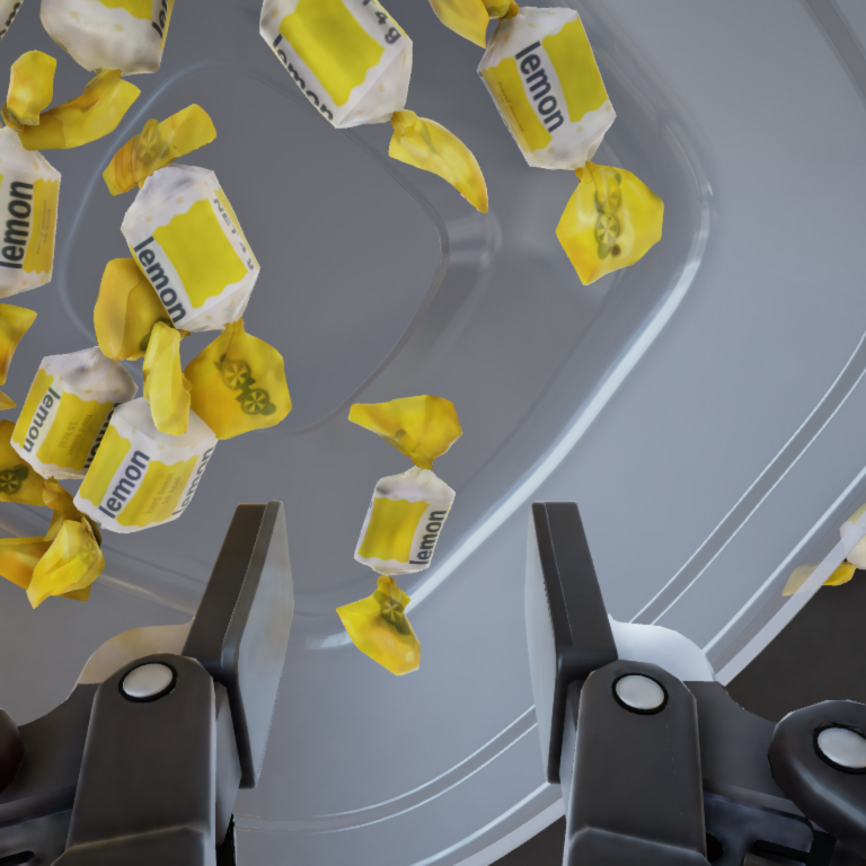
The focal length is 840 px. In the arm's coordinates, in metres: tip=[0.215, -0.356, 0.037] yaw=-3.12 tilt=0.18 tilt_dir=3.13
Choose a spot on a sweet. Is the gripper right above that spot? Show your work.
Sweet: pixel (429, 433)
Spot straight below the gripper: (384, 457)
Error right in the image ≈ 0.007 m
Error up in the image ≈ 0.010 m
Image right, in the arm's axes = (cos(yaw), sin(yaw)) = (cos(-3.12), sin(-3.12)) = (-1.000, -0.022)
Image up, in the arm's axes = (-sin(yaw), cos(yaw)) = (0.022, -1.000)
Move = error right × image right + error up × image up = 0.007 × (-1.000, -0.022) + 0.010 × (0.022, -1.000) = (-0.007, -0.010) m
New position = tip + move = (0.215, -0.356) + (-0.007, -0.010) = (0.208, -0.366) m
Distance to move = √((-0.007)² + (-0.010)²) = 0.012 m
Lined up (within 0.02 m)? 0.012 < 0.02, so yes
